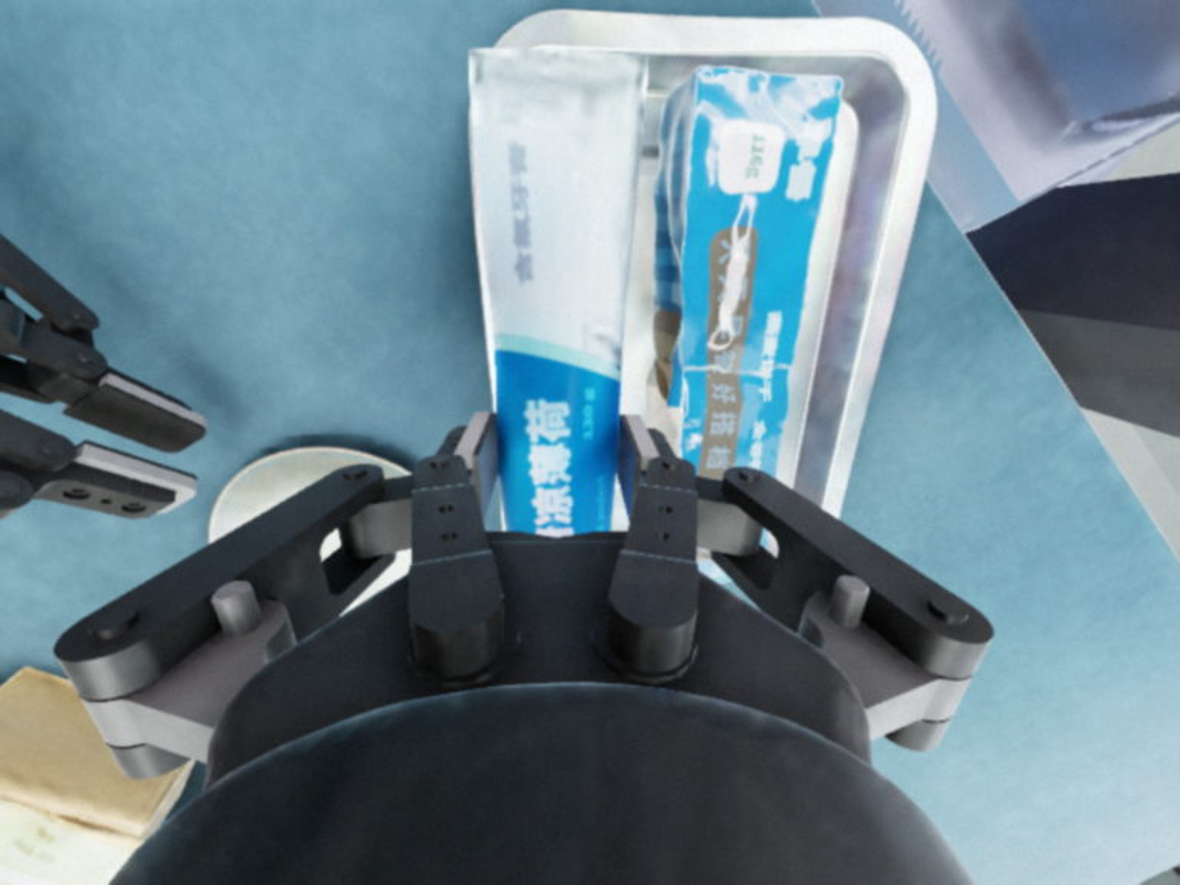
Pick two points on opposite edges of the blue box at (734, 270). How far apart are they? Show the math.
True span ~ 6.0 cm
Edges: (653, 257), (806, 282)
Span in pixels = sqrt((806 - 653)**2 + (282 - 257)**2) = 155 px
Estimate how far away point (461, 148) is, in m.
0.191
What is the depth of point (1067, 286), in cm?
37.9
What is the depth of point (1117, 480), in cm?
27.4
